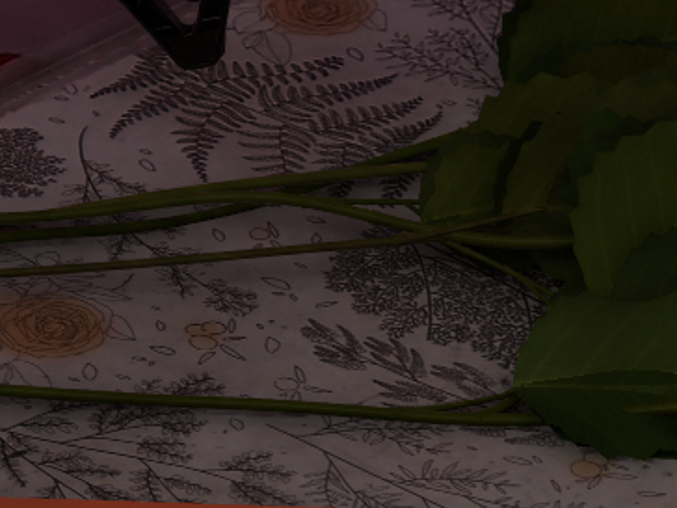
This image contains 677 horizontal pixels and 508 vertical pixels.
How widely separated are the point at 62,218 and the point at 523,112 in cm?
16.4

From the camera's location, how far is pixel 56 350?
1.864 meters

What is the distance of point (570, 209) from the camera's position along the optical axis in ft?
6.229

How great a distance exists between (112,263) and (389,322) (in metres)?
0.095

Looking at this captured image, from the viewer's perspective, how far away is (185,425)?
1.829 m

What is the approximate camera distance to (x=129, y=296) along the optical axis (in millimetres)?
1894

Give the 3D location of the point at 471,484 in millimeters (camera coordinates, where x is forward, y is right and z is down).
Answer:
(1805, 43, 74)

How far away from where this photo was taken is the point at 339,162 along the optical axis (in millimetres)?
1974

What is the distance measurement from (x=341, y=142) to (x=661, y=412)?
209 mm

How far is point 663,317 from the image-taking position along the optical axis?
185.8 centimetres

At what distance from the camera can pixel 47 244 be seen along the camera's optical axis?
192.1cm

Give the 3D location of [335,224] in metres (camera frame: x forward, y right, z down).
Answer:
(1.938, -0.001, -0.010)

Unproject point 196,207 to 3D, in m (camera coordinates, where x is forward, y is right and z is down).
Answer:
(1.945, -0.049, -0.016)

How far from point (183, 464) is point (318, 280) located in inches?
4.81

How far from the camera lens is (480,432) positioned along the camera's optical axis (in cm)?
183.1

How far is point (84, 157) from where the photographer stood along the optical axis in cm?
197.1
